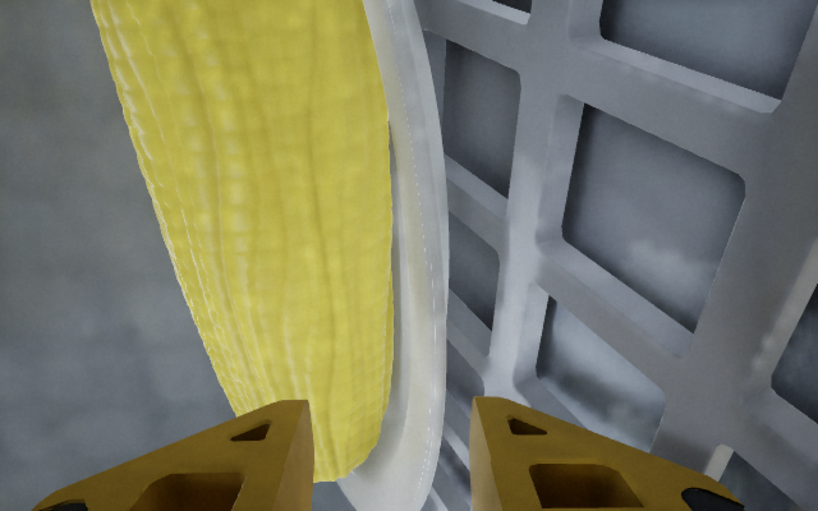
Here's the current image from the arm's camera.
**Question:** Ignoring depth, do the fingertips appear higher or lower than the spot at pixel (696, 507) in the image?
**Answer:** higher

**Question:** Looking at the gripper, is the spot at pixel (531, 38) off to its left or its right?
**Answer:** right

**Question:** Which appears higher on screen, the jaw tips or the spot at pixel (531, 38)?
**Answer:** the spot at pixel (531, 38)

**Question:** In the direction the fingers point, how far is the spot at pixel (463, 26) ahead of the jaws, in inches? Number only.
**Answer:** 1.5

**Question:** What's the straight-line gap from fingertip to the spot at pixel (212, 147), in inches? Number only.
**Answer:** 2.2

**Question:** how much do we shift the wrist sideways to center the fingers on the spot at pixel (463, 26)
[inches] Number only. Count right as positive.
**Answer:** 0.5

